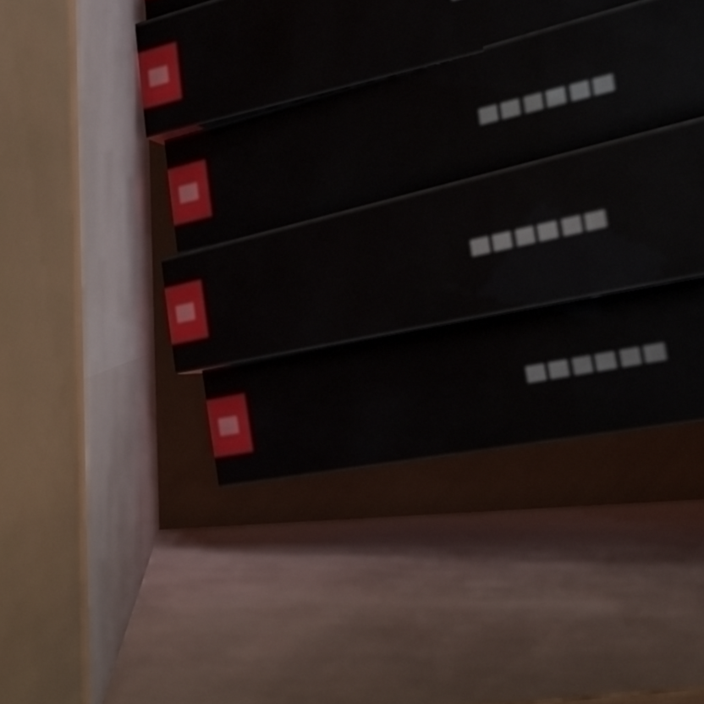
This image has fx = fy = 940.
Relative to the camera, the point at (106,211) sits at a depth of 0.128 m.
Relative to the camera, the black box located at (370,280) sits at a depth of 0.197 m.
Relative to the camera, the point at (305,404) sits at a depth of 0.208 m.
